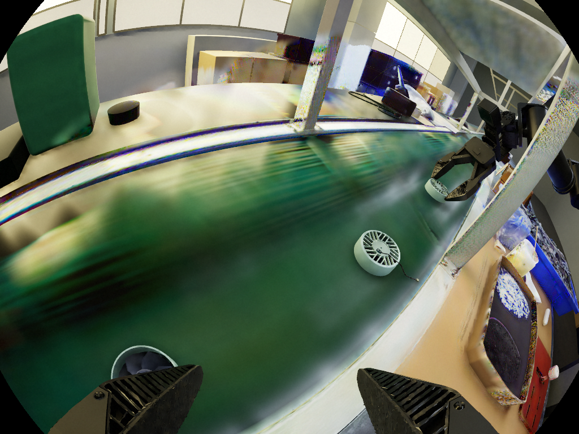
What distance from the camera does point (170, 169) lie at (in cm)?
33.2

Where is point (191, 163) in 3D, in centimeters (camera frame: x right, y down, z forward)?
(-16.7, -9.1, 35.4)

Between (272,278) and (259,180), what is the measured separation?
0.17 metres

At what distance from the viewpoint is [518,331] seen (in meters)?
0.21

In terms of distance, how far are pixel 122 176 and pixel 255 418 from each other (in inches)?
14.87

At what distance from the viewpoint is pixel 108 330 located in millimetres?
152

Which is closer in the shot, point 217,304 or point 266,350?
point 266,350

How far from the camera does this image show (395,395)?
0.198 feet

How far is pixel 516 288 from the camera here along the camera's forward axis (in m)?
0.27

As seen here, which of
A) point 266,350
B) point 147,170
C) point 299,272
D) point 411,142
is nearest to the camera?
point 266,350

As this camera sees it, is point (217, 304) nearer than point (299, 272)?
Yes

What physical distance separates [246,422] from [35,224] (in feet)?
1.28

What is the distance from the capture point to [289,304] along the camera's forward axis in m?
0.23

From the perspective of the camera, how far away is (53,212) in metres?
0.21

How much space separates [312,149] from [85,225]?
446 millimetres

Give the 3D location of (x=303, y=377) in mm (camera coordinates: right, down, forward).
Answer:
(13, 150, 174)

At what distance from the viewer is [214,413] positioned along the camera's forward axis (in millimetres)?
133
